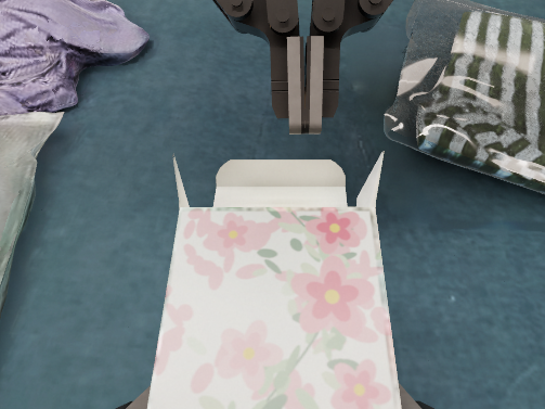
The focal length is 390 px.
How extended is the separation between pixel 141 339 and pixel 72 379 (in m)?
0.044

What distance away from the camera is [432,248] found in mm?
270

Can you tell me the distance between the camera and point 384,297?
0.327 ft

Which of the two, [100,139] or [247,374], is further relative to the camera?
[100,139]

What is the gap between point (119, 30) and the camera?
0.397m

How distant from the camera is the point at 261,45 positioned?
16.00 inches

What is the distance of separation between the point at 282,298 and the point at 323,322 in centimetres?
1.2

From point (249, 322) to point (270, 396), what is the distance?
0.058ft

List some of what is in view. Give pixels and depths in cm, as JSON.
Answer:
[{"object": "floral toothpaste box", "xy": [273, 310], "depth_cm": 9.9}]

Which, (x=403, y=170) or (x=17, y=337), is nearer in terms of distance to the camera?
(x=17, y=337)

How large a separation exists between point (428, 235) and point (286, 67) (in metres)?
0.177

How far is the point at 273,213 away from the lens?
11.4 cm

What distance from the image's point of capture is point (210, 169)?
319 mm

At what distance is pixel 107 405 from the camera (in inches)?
8.95

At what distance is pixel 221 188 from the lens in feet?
0.581

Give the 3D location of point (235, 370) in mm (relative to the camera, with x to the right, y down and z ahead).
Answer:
(-9, 39, 92)

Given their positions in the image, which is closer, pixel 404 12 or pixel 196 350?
pixel 196 350

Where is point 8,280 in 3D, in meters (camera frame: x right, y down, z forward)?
(-0.178, 0.051, 0.268)
